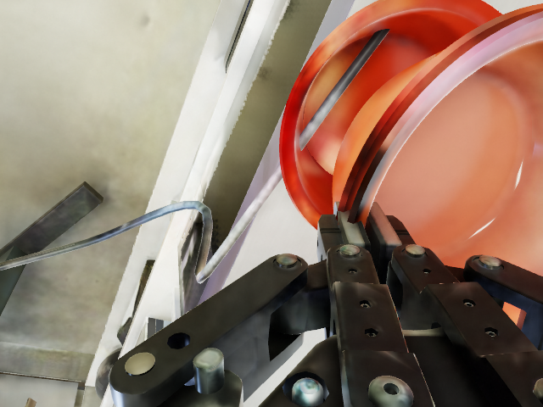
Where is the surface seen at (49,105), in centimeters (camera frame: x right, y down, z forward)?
(-56.6, -25.0, 111.7)

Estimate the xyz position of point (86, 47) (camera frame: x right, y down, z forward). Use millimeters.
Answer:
(-455, -382, 1075)

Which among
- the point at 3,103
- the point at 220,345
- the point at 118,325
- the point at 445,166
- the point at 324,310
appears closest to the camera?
the point at 220,345

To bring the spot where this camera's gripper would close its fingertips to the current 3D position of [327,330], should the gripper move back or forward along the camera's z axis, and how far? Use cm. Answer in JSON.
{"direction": "back", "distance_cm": 4.7}

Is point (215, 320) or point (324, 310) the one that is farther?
point (324, 310)

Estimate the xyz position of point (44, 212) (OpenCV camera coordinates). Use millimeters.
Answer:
(-645, 25, 1243)

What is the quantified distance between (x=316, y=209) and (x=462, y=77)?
14.3cm

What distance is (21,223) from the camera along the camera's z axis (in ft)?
4.079

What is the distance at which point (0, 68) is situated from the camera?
1056mm

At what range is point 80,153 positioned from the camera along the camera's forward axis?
1188 millimetres

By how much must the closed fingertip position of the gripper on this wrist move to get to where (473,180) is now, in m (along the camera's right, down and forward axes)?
(0.073, -0.020, 0.056)

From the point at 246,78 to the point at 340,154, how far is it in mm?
498

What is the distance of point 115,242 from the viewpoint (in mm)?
1333

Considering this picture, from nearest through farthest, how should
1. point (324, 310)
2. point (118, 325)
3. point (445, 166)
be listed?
point (324, 310) → point (445, 166) → point (118, 325)

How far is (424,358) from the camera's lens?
8.7 cm

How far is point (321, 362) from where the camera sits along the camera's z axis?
0.086 m

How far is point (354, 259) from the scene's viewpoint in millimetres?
121

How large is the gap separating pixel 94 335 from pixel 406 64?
4.826 feet

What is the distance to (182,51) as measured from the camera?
1125mm

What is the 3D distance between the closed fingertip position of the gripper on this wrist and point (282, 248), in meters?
0.172

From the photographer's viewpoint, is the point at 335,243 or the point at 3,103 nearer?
the point at 335,243

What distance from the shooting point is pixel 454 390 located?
8.0 centimetres

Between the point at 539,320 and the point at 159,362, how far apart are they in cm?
8.7

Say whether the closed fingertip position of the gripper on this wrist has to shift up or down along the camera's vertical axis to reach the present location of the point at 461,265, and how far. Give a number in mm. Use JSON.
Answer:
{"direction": "down", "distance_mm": 26}

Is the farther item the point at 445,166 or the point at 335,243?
the point at 445,166

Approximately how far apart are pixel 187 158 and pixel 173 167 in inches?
1.70

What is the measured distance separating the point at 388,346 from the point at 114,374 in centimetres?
5.1
